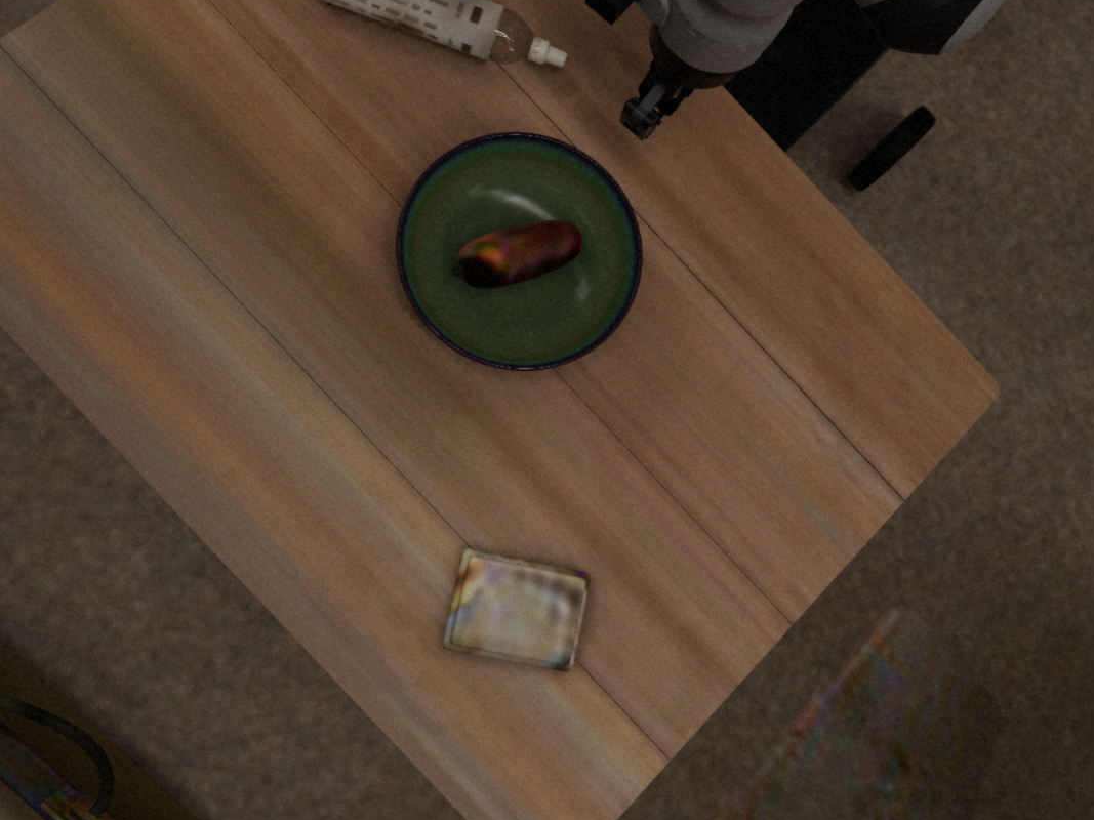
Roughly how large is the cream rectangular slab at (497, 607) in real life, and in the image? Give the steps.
Actual span ≈ 10.8 cm
Endpoints: (452, 598), (582, 624)
Apparent span = √((582 − 452)² + (624 − 598)²) = 133 px
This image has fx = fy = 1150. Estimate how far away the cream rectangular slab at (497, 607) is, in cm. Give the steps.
Depth = focal length × actual span / apparent span = 1150 × 10.8 / 133 = 93.4 cm
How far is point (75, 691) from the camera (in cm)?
125.7
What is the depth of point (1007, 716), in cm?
150.1
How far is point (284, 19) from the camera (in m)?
0.996
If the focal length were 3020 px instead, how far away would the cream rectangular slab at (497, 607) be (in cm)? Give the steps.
Depth = focal length × actual span / apparent span = 3020 × 10.8 / 133 = 245.2 cm
